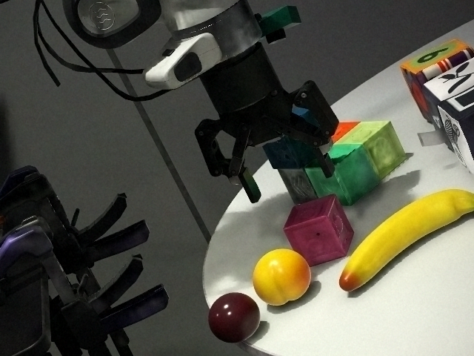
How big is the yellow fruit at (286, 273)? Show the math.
Real span ≈ 6.1 cm
Endpoints: (254, 286), (308, 265)
Span in the image = sqrt((308 - 254)^2 + (286 - 265)^2) = 58 px
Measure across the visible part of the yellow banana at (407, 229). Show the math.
Real span ≈ 16.2 cm
Endpoints: (341, 274), (466, 190)
Span in the image = sqrt((466 - 341)^2 + (274 - 190)^2) = 151 px
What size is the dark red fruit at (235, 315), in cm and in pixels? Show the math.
Real span ≈ 5.4 cm
Endpoints: (215, 335), (252, 299)
Span in the image = sqrt((252 - 215)^2 + (335 - 299)^2) = 52 px
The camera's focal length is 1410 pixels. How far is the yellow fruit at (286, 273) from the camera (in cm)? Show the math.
Distance from the camera = focal length * real span / span in the image = 1410 * 6.1 / 58 = 148.3 cm
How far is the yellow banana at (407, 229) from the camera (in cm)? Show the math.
Distance from the camera = focal length * real span / span in the image = 1410 * 16.2 / 151 = 151.3 cm
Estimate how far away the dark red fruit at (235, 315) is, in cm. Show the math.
Distance from the camera = focal length * real span / span in the image = 1410 * 5.4 / 52 = 146.4 cm
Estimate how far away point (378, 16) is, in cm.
260.6
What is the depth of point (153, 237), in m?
2.657
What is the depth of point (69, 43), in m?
1.583
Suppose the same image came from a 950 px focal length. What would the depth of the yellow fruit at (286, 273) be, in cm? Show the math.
Distance from the camera = focal length * real span / span in the image = 950 * 6.1 / 58 = 99.9 cm
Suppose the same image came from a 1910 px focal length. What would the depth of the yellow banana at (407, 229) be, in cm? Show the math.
Distance from the camera = focal length * real span / span in the image = 1910 * 16.2 / 151 = 204.9 cm
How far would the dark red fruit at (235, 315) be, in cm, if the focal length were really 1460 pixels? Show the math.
Distance from the camera = focal length * real span / span in the image = 1460 * 5.4 / 52 = 151.6 cm
